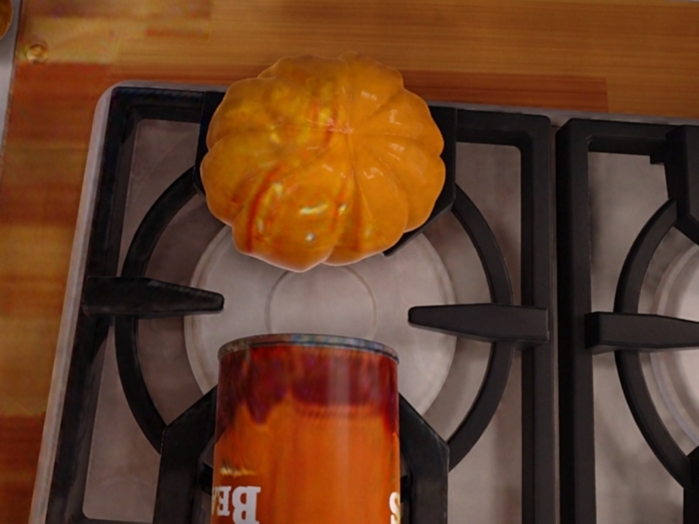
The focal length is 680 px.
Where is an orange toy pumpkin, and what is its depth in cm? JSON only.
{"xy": [334, 194], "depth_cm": 16.0}
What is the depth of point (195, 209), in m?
0.216
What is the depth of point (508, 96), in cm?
24.3
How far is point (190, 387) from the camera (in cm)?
20.4
